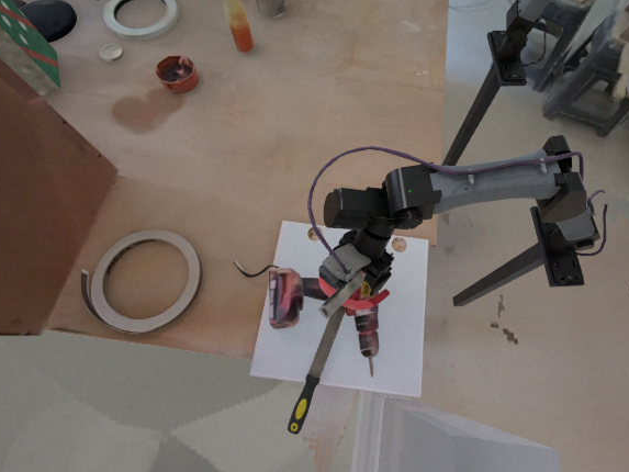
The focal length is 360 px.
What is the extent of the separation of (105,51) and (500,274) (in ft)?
4.50

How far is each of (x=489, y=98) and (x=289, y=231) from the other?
88.0cm

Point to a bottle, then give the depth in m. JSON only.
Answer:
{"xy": [244, 38], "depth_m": 1.049}

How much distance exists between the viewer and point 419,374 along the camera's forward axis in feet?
2.39

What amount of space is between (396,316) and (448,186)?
1.239 feet

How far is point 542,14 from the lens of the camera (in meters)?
1.67

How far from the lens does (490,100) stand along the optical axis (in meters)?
1.20

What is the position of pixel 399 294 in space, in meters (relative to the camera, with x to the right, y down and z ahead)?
(0.194, 0.134, 0.792)

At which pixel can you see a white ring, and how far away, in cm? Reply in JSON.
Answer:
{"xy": [138, 34], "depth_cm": 111.8}

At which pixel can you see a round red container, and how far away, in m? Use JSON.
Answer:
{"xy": [175, 74], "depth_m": 1.062}

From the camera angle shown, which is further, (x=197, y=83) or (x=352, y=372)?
(x=197, y=83)

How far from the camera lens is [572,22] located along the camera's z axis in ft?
5.26

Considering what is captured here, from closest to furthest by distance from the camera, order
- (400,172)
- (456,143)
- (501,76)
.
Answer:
(400,172) < (501,76) < (456,143)

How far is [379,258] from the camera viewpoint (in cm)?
63.2

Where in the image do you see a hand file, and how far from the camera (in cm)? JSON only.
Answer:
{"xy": [300, 414], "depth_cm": 71.7}

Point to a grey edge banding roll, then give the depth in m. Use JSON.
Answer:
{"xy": [181, 304], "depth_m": 0.816}

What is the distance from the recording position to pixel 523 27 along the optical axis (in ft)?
3.01

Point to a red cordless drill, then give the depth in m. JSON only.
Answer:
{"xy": [288, 314], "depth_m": 0.707}

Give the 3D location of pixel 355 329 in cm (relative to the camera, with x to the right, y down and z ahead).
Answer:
(9.1, 20.5, 77.1)

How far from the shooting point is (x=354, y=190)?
1.772ft

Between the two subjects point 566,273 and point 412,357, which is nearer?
point 412,357

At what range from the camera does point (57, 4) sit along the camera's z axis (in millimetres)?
1179

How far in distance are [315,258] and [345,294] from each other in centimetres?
16.2
